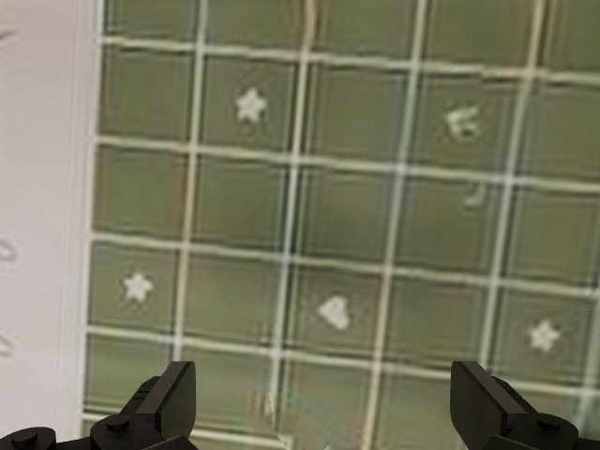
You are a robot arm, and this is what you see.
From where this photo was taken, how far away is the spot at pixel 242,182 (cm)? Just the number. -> 21.9
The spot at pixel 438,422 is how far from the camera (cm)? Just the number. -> 22.3
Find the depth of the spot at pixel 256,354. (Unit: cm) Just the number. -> 22.7
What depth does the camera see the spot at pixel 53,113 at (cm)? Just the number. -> 22.3
